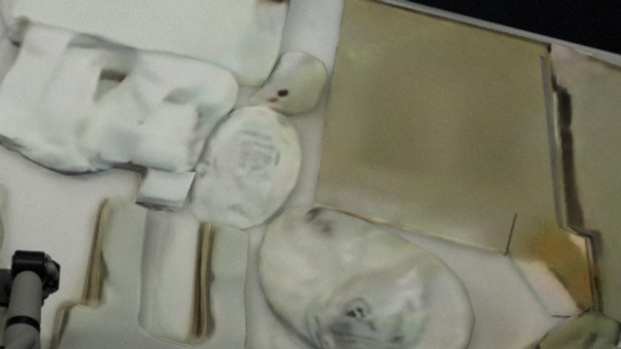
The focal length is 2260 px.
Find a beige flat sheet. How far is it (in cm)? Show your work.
Location: (428, 149)
Edges: (328, 99), (549, 154)
Size in pixels = sqrt((549 - 328)**2 + (154 - 99)**2) = 228 px
True size ~ 51.6 cm
Distance = focal length * true size / size in pixels = 2260 * 51.6 / 228 = 511.5 cm
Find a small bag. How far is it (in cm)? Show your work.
Location: (296, 72)
Edges: (273, 72), (316, 104)
Size in pixels = sqrt((316 - 273)**2 + (104 - 72)**2) = 54 px
True size ~ 11.4 cm
Distance = focal length * true size / size in pixels = 2260 * 11.4 / 54 = 477.1 cm
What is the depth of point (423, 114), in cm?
486.8
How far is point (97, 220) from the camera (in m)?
4.576
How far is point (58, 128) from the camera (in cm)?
456.3
